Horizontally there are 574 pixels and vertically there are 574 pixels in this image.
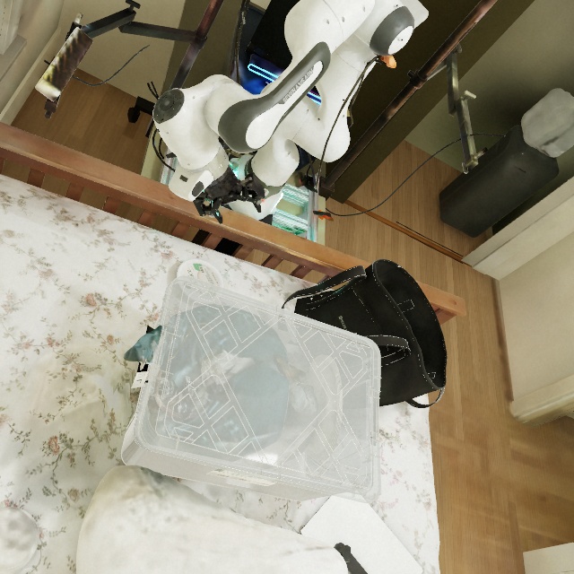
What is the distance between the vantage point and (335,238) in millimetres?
3203

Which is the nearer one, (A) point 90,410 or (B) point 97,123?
(A) point 90,410

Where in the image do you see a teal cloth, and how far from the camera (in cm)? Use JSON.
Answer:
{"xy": [139, 354], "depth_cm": 112.3}

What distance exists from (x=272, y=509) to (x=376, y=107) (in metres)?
2.053

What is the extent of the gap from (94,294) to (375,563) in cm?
96.3

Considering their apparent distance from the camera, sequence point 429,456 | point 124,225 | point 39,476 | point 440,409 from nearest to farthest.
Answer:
point 39,476 → point 124,225 → point 429,456 → point 440,409

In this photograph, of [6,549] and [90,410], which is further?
[90,410]

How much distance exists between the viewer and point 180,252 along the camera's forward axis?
163.6 cm

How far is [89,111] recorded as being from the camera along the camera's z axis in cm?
278.4

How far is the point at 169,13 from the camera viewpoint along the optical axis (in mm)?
2607

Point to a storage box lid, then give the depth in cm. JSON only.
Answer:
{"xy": [280, 373], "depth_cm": 128.6}

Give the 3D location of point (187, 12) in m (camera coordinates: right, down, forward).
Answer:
(-0.358, -0.993, 2.134)

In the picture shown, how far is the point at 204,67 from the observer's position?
2.025 metres

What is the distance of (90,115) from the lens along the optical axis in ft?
9.107

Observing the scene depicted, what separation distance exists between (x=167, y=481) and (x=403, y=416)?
769 mm

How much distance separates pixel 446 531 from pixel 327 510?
4.500ft

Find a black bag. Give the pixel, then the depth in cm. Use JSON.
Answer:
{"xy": [411, 356], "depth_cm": 149.8}

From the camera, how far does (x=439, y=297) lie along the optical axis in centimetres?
191.8

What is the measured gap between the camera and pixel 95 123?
9.080 ft

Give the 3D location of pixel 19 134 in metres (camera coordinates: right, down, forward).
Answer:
(-0.648, -0.370, 1.430)
